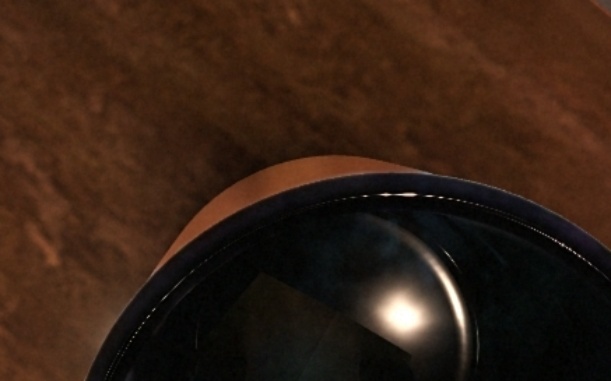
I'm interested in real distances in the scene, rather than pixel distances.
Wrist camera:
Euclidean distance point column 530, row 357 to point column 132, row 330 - 4 inches
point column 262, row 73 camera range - 8 inches
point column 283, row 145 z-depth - 9 inches
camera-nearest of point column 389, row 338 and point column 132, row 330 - point column 132, row 330
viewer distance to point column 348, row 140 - 9 inches
